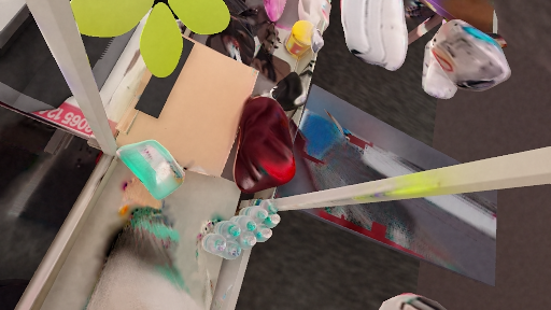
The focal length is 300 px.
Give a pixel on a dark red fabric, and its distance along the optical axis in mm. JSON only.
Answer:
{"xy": [258, 161], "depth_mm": 1086}

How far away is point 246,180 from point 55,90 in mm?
673

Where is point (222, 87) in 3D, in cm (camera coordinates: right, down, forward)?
(-20.6, -26.0, 117.1)

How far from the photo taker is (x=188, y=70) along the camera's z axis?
1.132 m

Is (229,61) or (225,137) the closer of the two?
(225,137)

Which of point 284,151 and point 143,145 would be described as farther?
point 284,151

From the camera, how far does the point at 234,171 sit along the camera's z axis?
112.7 cm

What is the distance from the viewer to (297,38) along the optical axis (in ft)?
4.473

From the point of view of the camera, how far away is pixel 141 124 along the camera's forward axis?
102.0 cm

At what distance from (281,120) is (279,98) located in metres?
0.160

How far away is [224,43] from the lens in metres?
1.205

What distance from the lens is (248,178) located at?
44.39 inches

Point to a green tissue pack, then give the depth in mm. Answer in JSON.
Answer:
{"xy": [137, 155], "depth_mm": 895}

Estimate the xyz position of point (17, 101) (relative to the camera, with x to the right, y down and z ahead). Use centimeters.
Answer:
(-76.4, -15.8, 90.0)

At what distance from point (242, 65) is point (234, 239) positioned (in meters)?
0.683

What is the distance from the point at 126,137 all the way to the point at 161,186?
0.738ft

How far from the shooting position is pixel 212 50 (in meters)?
1.194

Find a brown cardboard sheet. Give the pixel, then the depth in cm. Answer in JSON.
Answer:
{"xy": [207, 124], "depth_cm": 111.4}

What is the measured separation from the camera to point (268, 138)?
1.112m
